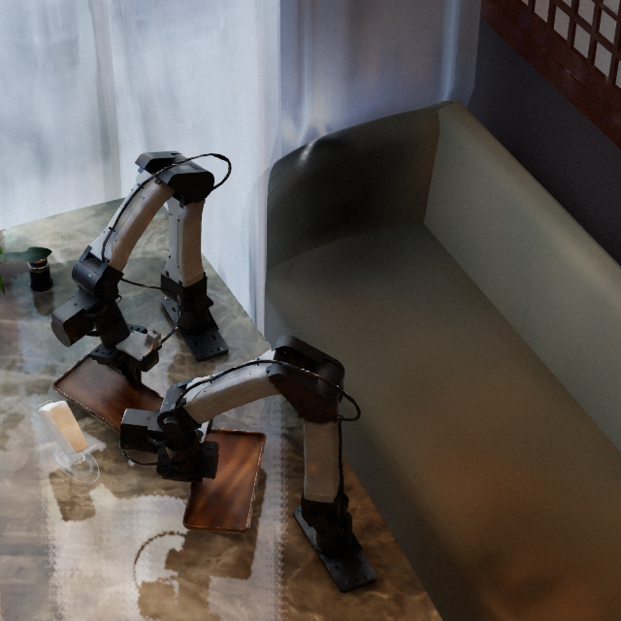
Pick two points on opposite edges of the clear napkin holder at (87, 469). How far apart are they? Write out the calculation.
Actual span ≈ 14.2 cm
Edge pixels: (42, 422), (98, 474)
Span in pixels = √((98 − 42)² + (474 − 422)²) = 76 px
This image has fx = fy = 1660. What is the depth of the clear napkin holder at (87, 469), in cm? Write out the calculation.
Depth = focal length × actual span / span in pixels = 1660 × 14.2 / 76 = 310.2 cm
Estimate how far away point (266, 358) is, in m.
2.619
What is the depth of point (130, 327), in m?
3.143
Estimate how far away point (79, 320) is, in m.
3.034
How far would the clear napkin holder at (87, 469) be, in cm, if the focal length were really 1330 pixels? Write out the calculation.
Depth = focal length × actual span / span in pixels = 1330 × 14.2 / 76 = 248.5 cm
